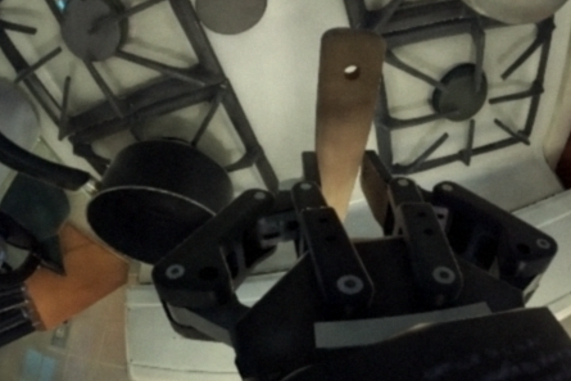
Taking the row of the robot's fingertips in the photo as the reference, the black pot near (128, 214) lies below it.
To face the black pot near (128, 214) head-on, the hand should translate 258 mm left and 177 mm down.
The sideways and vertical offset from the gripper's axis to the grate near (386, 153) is 110 mm right and 90 mm down.
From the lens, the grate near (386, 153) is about 413 mm away.
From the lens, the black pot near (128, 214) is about 417 mm away.
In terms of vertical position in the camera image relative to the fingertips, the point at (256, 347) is further down.
